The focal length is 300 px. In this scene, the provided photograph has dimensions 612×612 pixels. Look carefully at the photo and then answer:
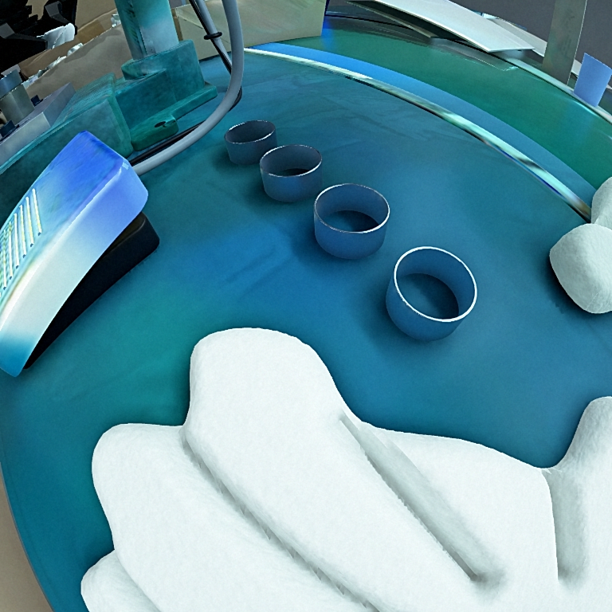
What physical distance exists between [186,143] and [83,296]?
8.0cm

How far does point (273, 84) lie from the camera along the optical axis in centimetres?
16.7

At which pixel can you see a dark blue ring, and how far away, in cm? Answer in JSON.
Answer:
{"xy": [355, 245], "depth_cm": 7.9}

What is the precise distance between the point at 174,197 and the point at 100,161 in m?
0.040

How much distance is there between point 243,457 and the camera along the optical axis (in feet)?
0.157

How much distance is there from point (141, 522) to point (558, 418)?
10.3cm

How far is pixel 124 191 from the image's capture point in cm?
6.7

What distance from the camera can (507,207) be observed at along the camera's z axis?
0.311 feet

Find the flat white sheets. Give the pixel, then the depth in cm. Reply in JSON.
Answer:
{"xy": [429, 20], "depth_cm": 22.6}

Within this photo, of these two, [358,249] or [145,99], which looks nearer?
[358,249]

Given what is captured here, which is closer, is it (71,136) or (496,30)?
(71,136)

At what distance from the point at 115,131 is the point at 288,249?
0.122 metres

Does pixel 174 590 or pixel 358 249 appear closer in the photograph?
pixel 174 590

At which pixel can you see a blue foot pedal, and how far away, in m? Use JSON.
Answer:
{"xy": [86, 186], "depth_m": 0.064}

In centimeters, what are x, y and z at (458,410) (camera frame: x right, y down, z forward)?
(3.6, 2.5, 6.1)

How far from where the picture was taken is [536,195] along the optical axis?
0.099m

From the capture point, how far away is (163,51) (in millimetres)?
120

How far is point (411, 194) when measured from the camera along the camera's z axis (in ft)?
0.323

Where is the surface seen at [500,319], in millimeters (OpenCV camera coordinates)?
(55, 4, 72)

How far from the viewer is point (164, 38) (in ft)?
0.384
